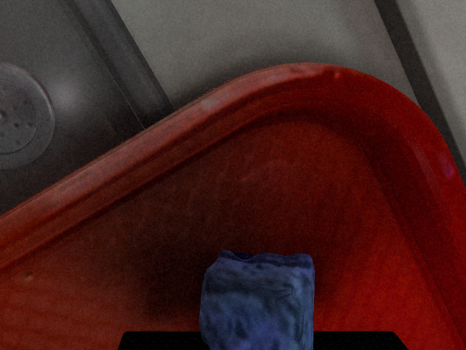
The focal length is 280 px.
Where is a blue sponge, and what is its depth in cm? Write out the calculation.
Position in the image: (270, 323)
Edge pixels: (198, 323), (313, 326)
Apparent size = √((313 - 198)² + (326 - 323)²) = 115 px
Real size ≈ 3.0 cm
Depth = focal length × real size / apparent size = 280 × 3.0 / 115 = 7.3 cm
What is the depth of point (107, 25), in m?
0.10
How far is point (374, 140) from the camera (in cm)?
10.1
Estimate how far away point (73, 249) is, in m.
0.10
